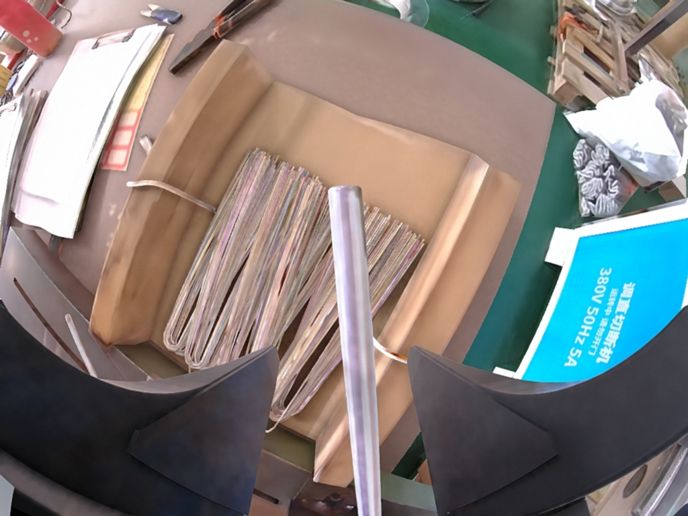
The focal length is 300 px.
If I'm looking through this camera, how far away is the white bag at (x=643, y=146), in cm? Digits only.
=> 60.3
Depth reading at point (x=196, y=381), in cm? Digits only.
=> 6.1
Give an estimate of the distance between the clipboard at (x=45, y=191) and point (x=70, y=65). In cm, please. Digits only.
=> 23.3
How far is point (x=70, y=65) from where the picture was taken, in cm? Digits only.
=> 27.0
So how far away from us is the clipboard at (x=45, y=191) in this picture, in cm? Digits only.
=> 25.0
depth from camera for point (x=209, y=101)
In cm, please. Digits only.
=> 20.2
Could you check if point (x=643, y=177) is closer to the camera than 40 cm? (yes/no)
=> No
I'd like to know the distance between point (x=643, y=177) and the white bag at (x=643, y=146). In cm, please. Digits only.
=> 14.4
